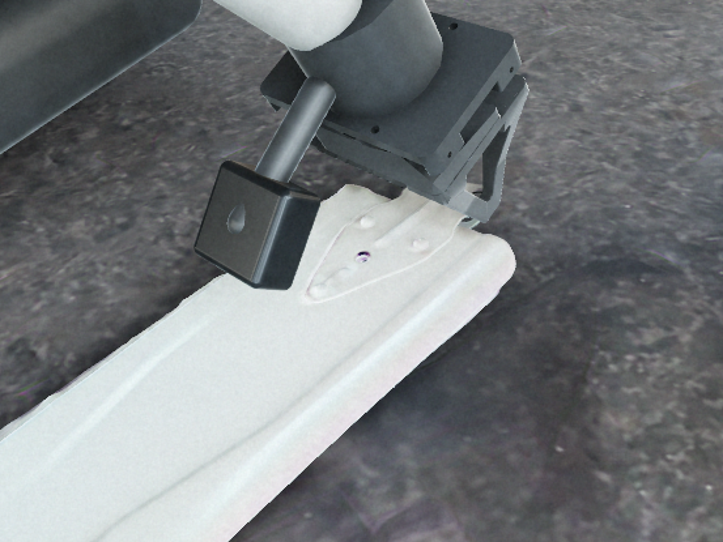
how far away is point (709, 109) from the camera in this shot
549 millimetres.

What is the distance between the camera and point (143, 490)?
324 millimetres.

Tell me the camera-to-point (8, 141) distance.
440 millimetres.

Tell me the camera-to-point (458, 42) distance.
363 millimetres.

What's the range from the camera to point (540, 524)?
321 millimetres.

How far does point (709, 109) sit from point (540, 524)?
336 millimetres.

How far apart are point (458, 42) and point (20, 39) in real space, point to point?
218 millimetres.

